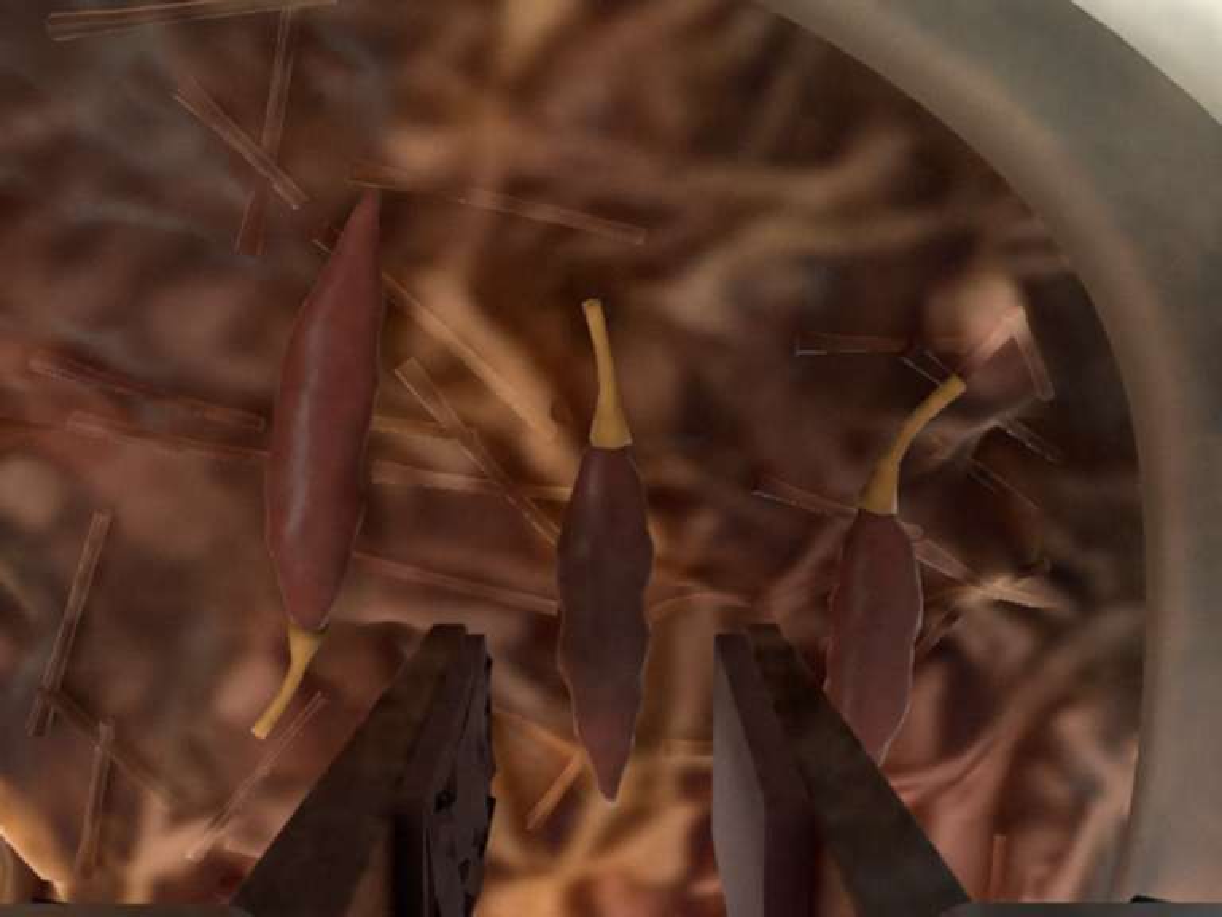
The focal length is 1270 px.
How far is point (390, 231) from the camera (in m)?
0.127
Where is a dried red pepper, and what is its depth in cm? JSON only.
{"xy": [600, 602], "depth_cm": 13.5}
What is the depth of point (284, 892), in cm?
7.0
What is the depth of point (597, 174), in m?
0.128
